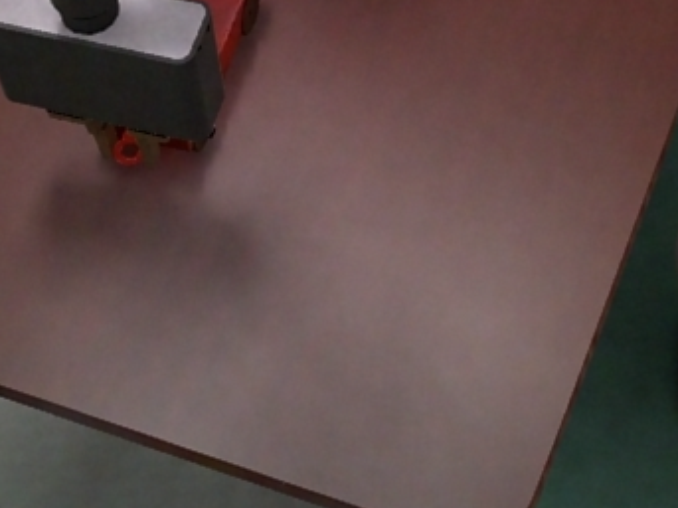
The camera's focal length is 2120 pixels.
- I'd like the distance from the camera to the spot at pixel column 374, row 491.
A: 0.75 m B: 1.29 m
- B
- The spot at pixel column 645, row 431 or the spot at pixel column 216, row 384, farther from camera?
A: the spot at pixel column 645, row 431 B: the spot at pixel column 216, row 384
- A
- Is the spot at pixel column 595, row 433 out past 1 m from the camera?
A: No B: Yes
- B
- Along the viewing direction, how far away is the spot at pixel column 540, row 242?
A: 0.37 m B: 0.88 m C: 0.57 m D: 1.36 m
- D
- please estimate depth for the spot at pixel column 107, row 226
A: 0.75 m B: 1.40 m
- B
